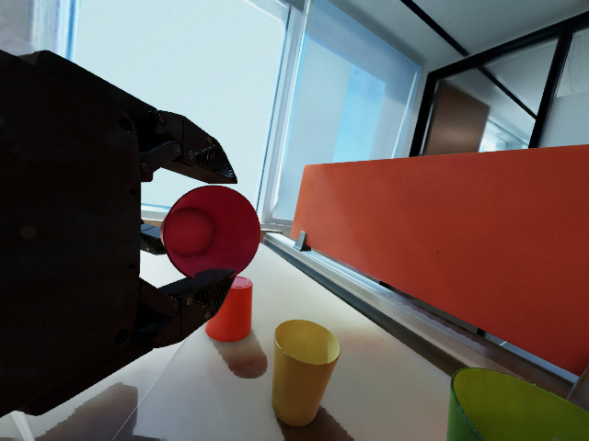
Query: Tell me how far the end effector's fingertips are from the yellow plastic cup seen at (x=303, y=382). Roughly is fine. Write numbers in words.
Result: Sixteen centimetres.
